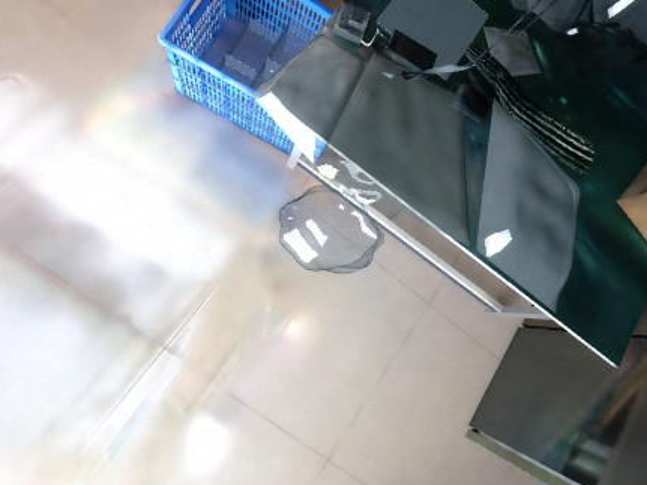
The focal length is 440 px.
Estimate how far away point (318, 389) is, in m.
1.878
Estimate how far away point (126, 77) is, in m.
1.786
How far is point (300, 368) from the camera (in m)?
1.864
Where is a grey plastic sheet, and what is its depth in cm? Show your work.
Location: (315, 98)
Endpoints: (282, 130), (361, 59)
Apparent span = √((361 − 282)² + (130 − 59)²) = 106 px
True span ≈ 30.8 cm
Distance from the camera = focal length × true span / apparent span = 440 × 30.8 / 106 = 127.8 cm
